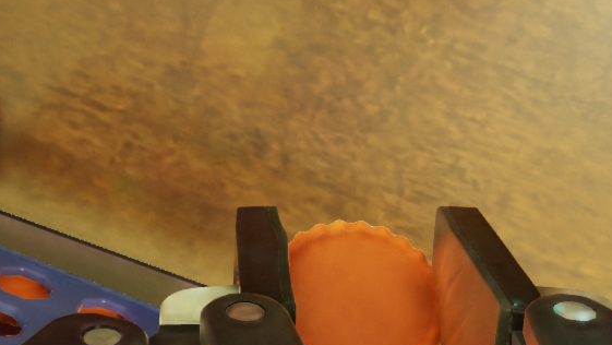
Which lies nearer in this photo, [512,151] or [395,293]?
[395,293]

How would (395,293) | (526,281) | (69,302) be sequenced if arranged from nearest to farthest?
(526,281) < (395,293) < (69,302)

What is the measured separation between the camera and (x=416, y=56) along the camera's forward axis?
1.329ft

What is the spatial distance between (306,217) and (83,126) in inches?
4.16

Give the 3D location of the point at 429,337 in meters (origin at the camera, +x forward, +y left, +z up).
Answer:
(0.167, -0.020, -0.028)

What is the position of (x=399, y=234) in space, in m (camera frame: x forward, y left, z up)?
(0.428, -0.040, -0.026)

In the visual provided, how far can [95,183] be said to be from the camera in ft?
1.414

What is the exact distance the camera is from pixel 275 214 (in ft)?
0.537

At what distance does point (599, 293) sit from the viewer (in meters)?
0.429

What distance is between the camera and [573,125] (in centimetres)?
40.9

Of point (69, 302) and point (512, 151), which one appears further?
point (512, 151)

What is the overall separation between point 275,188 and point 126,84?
79mm

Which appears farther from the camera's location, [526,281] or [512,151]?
[512,151]

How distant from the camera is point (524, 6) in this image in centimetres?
39.7

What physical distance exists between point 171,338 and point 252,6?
289 millimetres

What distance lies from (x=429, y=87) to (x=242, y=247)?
0.267 meters

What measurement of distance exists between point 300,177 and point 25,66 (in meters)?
0.130

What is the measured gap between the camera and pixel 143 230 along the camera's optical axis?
17.16 inches

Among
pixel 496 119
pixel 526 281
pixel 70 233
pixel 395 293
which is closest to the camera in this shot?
pixel 526 281

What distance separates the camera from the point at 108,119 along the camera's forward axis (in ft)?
1.384

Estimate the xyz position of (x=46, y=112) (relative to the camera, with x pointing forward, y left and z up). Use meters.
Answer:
(0.423, 0.115, 0.026)

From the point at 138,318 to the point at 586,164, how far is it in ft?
0.631

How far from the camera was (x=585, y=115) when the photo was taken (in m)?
0.408
